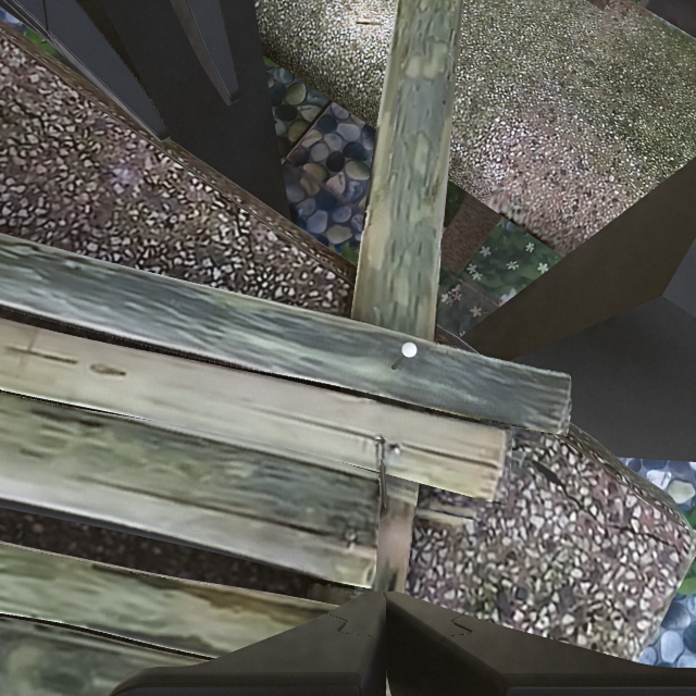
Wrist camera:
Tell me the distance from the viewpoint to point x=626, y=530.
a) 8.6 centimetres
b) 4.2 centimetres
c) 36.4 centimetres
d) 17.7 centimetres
d
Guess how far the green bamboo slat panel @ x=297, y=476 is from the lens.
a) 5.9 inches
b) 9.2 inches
a
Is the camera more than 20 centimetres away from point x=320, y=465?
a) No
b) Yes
a
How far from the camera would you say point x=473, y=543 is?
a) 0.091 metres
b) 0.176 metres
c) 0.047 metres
b
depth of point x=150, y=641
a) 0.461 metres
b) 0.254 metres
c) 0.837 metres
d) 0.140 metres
d
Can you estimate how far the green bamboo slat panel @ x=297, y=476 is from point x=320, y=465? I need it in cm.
0.9 centimetres
